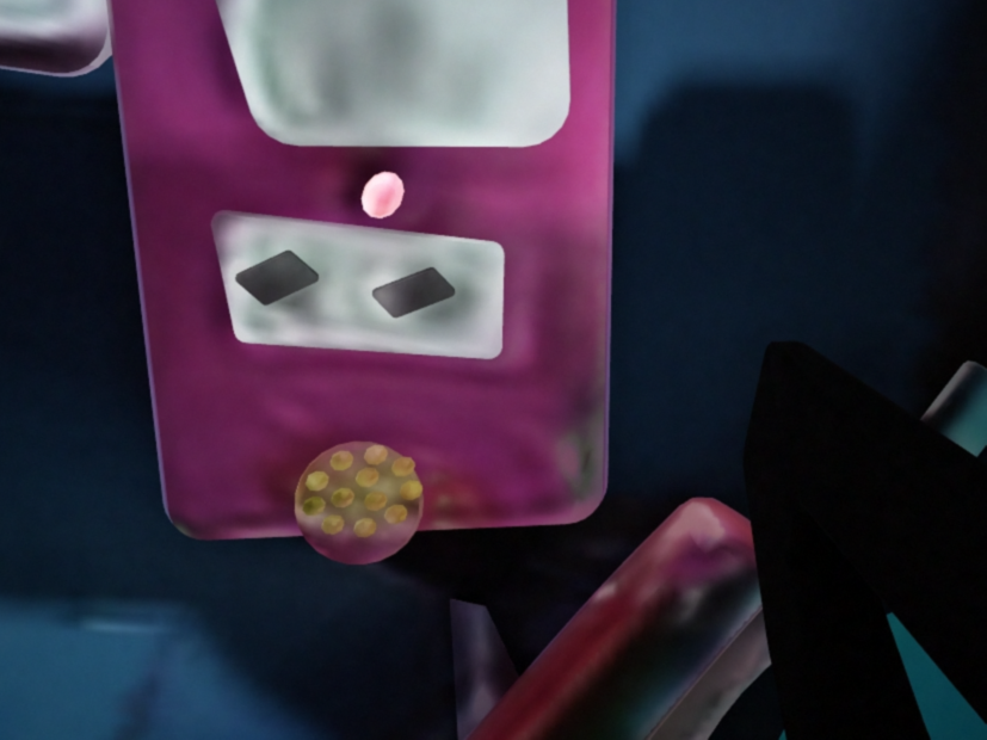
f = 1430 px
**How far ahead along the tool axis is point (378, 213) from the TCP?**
Approx. 3.6 cm.

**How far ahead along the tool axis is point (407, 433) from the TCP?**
Approx. 3.0 cm.

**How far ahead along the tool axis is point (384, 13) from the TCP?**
Approx. 4.3 cm.

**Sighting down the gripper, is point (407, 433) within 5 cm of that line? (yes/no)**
Yes

